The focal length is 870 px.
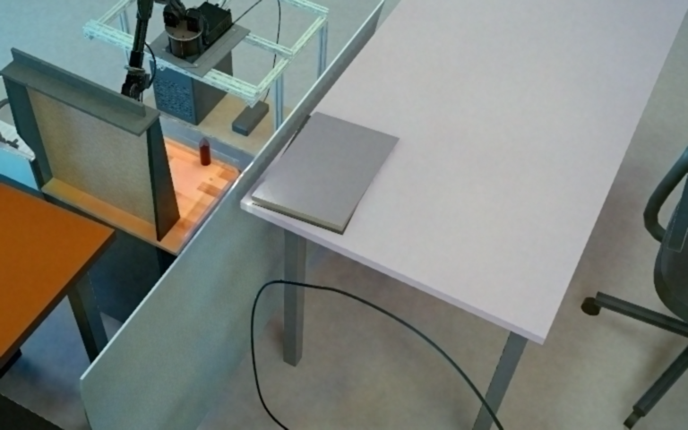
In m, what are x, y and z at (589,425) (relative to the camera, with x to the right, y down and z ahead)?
(0.668, 0.573, 2.360)

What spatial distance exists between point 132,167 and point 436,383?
1057 millimetres

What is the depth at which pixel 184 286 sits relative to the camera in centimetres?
190.8

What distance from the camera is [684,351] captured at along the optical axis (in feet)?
7.83

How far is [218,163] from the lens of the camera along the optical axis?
216.2 centimetres

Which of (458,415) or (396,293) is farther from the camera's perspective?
(396,293)

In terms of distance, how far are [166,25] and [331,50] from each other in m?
1.12

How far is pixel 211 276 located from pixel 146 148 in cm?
37.7

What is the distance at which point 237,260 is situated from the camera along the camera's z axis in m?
2.15

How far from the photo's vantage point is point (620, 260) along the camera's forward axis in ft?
8.94

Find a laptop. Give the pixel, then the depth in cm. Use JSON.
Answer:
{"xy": [315, 155], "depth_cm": 195.5}

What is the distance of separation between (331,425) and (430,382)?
30.7 centimetres

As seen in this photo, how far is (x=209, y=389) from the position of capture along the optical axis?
7.390ft

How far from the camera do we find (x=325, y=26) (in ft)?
8.22

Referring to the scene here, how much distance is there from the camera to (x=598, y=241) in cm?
276.8

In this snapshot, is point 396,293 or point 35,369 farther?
point 396,293

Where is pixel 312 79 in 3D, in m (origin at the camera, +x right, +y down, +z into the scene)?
(-0.117, -0.497, 3.173)
